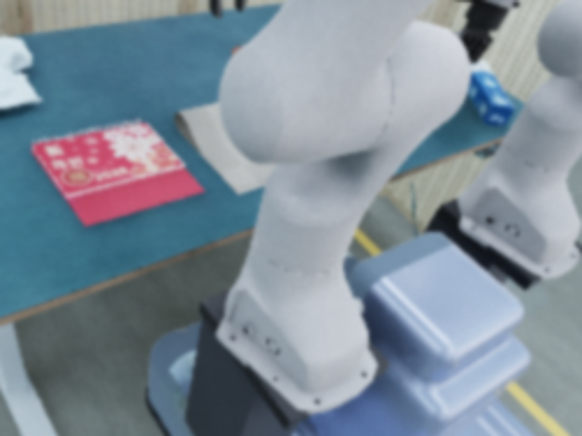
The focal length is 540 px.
**What depth would a depth sensor at the camera report for the blue toothpaste box at pixel (490, 114)? Give it in cm. Number only.**
130.3

**What is the depth value of the red desk calendar at pixel (117, 158)? Give it in cm. Number only.**
91.5

**Depth of the surface at (33, 182) minus depth of the surface at (302, 35)? Give it in cm. Number only.**
41.1

**Does the gap between the lens and the surface at (450, 293) exceed 40 centimeters? Yes or no?**
Yes.

**Does the surface at (418, 59) or the surface at (495, 358) sit farther from the camera?**
surface at (495, 358)

**Taking depth into account, what's the distance between the red desk calendar at pixel (117, 158) and the blue toothpaste box at pixel (490, 114)? Give it in cm. Number only.**
84.1

**The surface at (49, 49) is how far from the camera? Give it in cm. Number only.**
115.1

**If I drew a straight line from the surface at (212, 158) to the surface at (33, 182), how long would it be? Give it in cm. Number only.**
30.4

